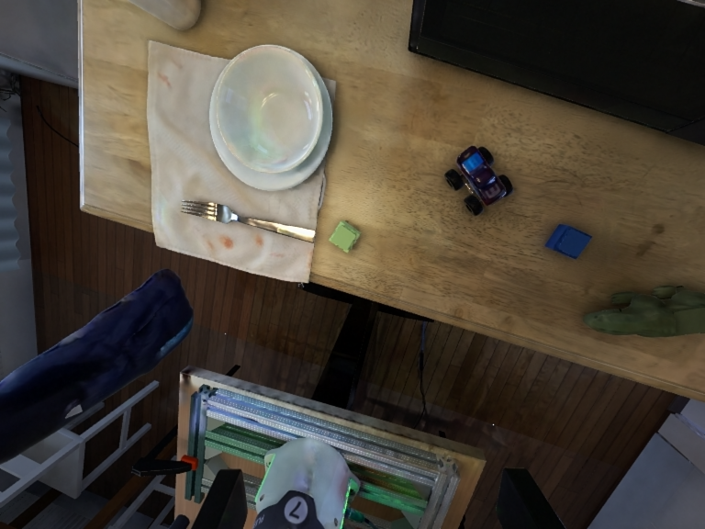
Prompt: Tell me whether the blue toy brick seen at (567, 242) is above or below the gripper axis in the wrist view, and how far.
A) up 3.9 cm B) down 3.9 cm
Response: A

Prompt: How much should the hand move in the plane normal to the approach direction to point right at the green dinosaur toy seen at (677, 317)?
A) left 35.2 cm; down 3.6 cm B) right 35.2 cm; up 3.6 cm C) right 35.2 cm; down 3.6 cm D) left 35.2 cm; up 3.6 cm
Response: C

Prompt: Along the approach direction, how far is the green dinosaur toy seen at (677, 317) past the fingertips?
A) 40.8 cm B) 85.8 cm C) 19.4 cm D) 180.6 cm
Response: C

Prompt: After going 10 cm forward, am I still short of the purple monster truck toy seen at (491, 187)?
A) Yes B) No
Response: A

